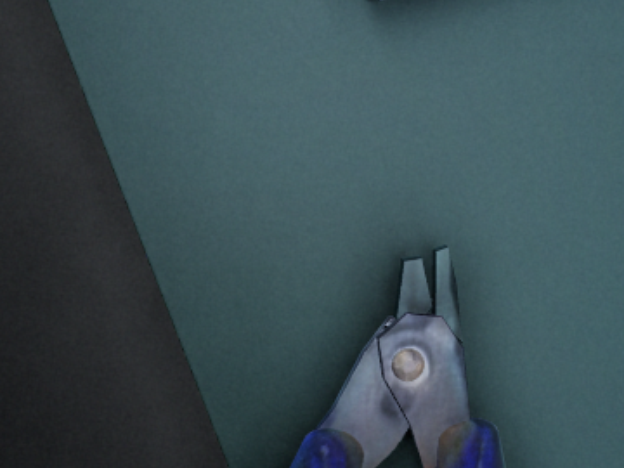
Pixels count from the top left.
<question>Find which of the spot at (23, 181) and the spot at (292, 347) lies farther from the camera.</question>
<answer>That would be the spot at (23, 181).</answer>
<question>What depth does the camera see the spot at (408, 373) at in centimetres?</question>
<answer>It's roughly 17.3 cm from the lens.</answer>
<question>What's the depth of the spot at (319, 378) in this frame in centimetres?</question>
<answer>About 18.3 cm from the camera.</answer>
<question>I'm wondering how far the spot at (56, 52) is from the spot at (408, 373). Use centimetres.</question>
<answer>I get 51.1 cm.</answer>
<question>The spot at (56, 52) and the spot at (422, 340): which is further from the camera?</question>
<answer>the spot at (56, 52)</answer>
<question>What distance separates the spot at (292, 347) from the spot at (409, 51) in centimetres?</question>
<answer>Roughly 6.3 cm in a straight line.</answer>
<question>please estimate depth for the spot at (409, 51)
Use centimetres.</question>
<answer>Maybe 18.0 cm.</answer>
